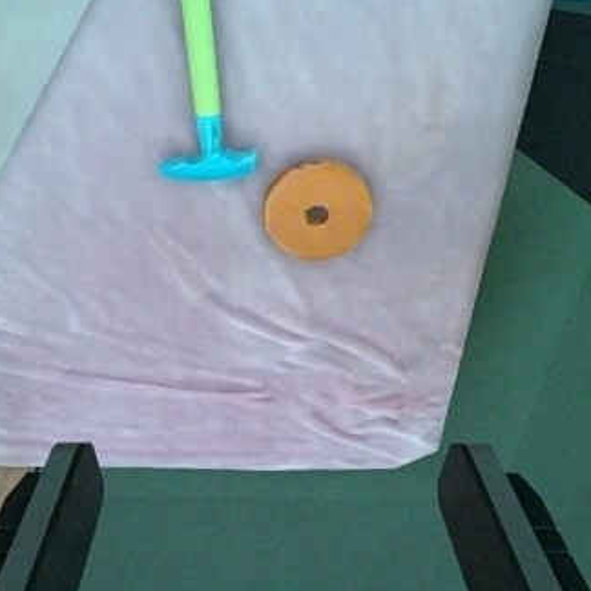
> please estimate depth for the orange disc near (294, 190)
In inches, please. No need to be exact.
14 in
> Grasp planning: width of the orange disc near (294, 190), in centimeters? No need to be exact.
9 cm
